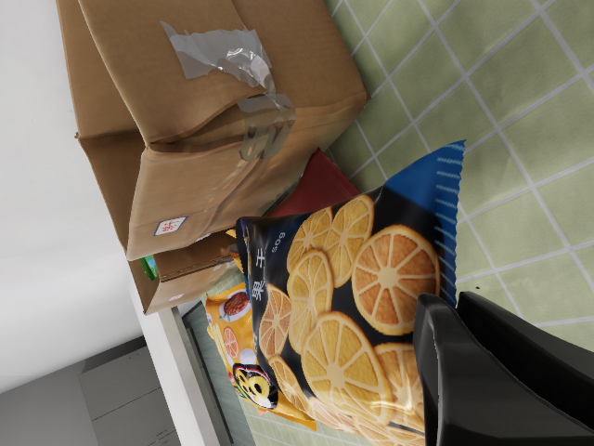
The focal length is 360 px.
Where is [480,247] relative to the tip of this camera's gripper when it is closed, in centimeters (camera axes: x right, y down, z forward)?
(7.5, -1.4, 12.5)

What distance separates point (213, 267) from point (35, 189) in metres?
0.30

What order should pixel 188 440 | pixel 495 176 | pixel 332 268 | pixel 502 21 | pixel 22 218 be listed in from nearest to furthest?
pixel 332 268, pixel 502 21, pixel 495 176, pixel 22 218, pixel 188 440

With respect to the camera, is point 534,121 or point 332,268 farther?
point 534,121

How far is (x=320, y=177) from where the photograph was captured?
13.02 inches

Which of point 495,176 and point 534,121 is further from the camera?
point 495,176

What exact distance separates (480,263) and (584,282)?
0.06 meters

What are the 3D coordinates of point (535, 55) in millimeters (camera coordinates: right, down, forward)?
(126, -88, 190)

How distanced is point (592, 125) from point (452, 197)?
0.12 metres

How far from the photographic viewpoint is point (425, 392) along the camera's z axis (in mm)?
105

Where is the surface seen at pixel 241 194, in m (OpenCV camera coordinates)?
(-0.054, -0.027, 0.350)

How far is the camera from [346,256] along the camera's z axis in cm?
15.3

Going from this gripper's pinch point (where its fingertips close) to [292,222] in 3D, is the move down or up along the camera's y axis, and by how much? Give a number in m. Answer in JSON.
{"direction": "up", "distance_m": 0.031}

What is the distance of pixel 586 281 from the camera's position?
198 millimetres

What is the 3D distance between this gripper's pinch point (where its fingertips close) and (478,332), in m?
0.02

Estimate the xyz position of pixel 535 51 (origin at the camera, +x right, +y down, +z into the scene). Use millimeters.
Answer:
(126, -90, 189)

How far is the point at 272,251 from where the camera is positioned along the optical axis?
0.764 feet

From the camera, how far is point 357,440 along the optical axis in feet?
1.48

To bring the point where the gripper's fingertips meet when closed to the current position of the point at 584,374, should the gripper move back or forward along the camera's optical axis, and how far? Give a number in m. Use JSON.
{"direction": "back", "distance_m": 0.052}

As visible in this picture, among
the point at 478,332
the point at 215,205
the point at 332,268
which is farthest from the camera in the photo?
the point at 215,205

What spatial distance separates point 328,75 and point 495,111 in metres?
0.12

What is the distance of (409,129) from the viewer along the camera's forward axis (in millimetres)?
267

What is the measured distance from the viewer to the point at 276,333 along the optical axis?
0.680ft

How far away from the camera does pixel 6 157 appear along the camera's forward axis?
1.465 ft

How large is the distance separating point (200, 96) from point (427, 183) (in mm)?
140

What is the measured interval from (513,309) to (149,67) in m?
0.27

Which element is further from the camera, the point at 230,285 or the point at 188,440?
the point at 188,440
